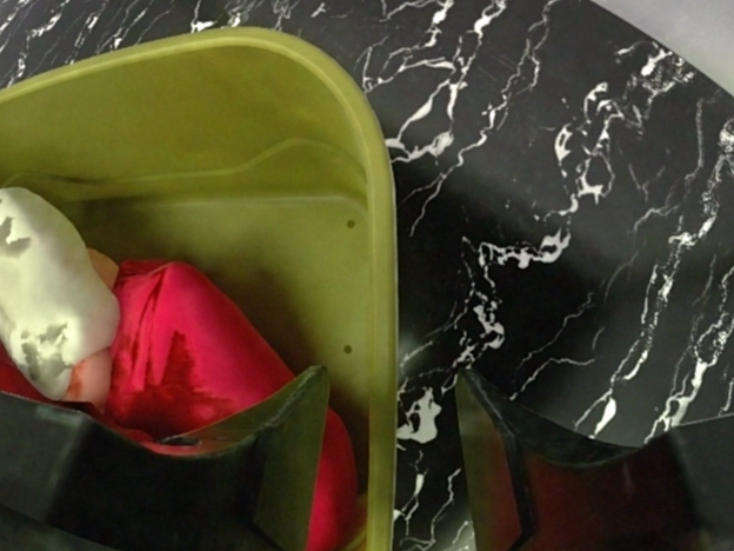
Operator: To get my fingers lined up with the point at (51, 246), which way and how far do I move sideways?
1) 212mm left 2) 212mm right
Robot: 1) 212mm left
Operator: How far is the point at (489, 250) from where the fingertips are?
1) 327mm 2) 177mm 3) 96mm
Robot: 2) 177mm
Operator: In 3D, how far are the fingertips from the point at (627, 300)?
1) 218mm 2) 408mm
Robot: 1) 218mm
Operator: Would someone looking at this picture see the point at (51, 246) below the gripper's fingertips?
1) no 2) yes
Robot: 1) no
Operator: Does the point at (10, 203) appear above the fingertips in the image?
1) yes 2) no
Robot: 1) yes
